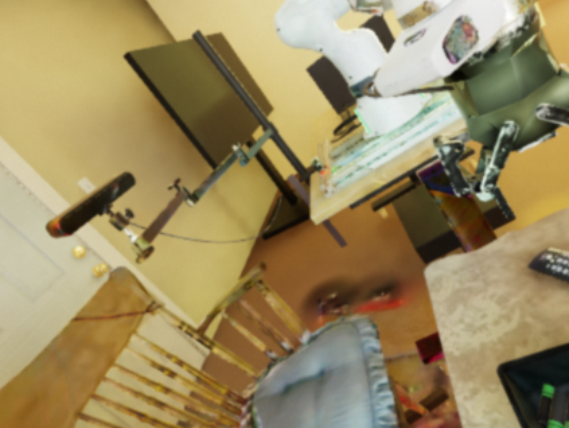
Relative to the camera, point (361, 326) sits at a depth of 34.8 inches.
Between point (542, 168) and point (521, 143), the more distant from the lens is point (542, 168).
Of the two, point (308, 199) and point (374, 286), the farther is point (374, 286).
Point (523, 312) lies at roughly 20.8 inches from the camera.
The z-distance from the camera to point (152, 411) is 67.9 inches.
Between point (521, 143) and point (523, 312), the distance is 13.4 inches.
